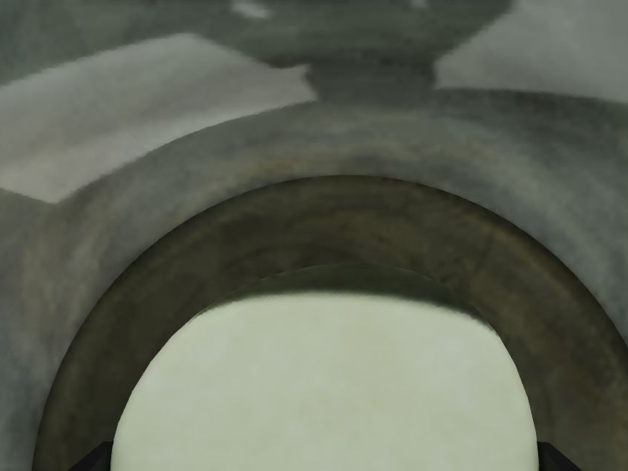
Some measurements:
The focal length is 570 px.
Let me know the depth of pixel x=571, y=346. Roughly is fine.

6 inches, roughly.

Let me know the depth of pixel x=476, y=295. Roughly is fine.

7 inches, roughly.

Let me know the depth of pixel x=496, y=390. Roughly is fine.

4 inches, roughly.

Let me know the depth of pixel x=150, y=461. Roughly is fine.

4 inches, roughly.

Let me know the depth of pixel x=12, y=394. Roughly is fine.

6 inches, roughly.

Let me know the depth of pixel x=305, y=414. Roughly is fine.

4 inches, roughly.

